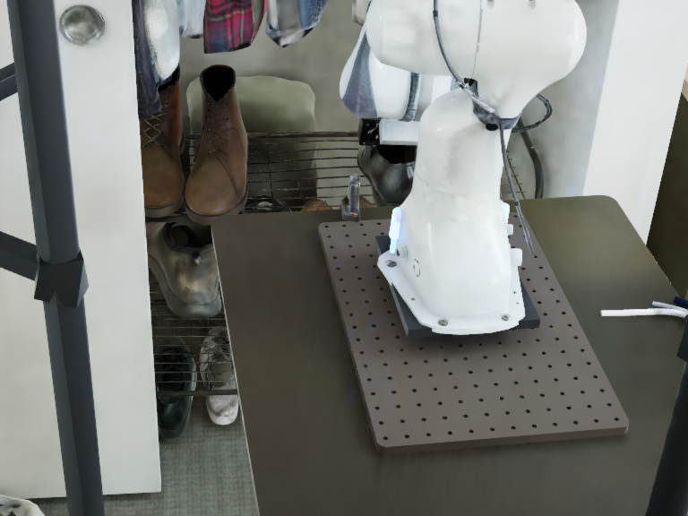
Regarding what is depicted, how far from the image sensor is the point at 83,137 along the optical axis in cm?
186.0

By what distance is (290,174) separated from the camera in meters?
2.535

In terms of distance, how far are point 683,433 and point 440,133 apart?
0.578 meters

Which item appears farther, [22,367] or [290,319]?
[22,367]

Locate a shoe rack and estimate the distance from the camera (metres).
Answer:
(292,133), 2.389 metres

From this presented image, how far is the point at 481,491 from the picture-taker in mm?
1363

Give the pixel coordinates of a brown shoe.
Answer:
(213, 167)

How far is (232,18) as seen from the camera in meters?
1.979

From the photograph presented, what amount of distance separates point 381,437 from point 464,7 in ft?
1.637

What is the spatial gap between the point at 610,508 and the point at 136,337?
998 mm

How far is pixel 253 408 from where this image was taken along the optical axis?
4.765ft

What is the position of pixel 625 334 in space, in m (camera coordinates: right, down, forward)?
(0.368, 0.100, 1.601)

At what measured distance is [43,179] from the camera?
97.1 centimetres

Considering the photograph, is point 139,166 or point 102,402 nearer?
point 139,166

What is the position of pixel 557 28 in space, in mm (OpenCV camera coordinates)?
(242, -261, 1392)

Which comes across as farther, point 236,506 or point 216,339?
point 216,339

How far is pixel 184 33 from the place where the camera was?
1985 millimetres

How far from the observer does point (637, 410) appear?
4.865ft

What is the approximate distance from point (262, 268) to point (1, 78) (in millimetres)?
532
